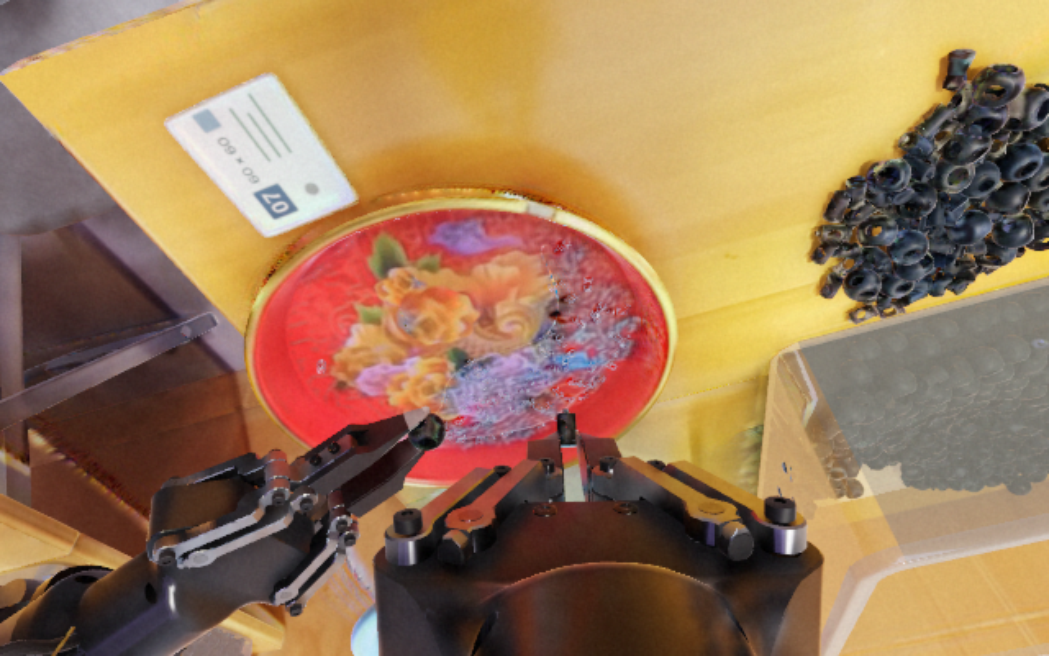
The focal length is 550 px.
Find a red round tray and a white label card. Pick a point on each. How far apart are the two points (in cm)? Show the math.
Red round tray: pixel (422, 279), depth ≈ 27.6 cm
White label card: pixel (287, 182), depth ≈ 23.3 cm
Gap across the image ≈ 6.2 cm
Depth gap = 27.6 − 23.3 = 4.3 cm
Straight-line distance = √(gap across the image² + depth gap²) = √(6.2² + 4.3²) = 7.5 cm
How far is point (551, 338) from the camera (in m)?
0.31
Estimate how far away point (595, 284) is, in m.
0.28
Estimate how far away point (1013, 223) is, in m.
0.29
